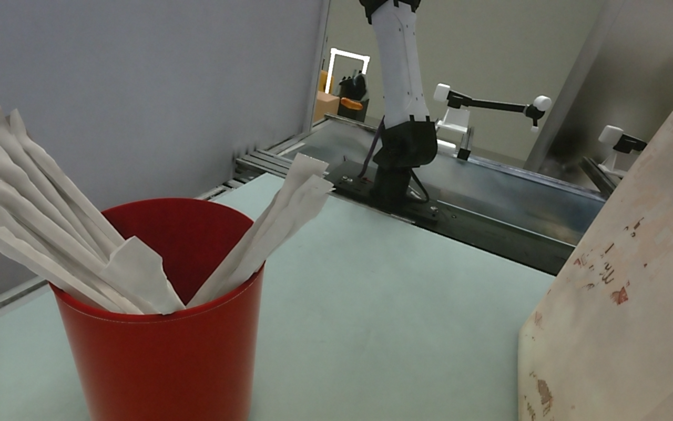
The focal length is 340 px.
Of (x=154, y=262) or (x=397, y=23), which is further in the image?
(x=397, y=23)

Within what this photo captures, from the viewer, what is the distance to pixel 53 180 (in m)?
0.170

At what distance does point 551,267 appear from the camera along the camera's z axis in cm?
54.2

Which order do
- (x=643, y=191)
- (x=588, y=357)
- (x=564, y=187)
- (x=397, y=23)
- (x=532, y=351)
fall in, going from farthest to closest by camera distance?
(x=564, y=187), (x=397, y=23), (x=532, y=351), (x=643, y=191), (x=588, y=357)

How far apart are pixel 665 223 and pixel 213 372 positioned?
28.3 cm

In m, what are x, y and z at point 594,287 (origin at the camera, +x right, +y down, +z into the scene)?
(0.205, 0.061, 0.268)

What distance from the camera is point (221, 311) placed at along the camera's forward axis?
16.4 cm

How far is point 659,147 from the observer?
0.884 ft

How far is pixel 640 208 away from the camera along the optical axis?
0.256 metres

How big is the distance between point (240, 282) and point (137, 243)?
74 millimetres

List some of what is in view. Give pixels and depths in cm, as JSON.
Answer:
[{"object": "wrapped straw", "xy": [312, 205], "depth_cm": 15.7}]

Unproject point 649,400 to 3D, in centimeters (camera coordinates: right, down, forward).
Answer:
(15.4, 9.3, 16.6)

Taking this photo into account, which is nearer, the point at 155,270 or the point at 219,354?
the point at 155,270

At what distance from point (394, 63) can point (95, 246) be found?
0.496 meters

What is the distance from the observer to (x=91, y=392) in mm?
177

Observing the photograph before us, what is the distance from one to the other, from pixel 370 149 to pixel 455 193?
0.245m

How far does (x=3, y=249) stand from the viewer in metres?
0.126

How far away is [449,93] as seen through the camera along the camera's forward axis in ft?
3.611
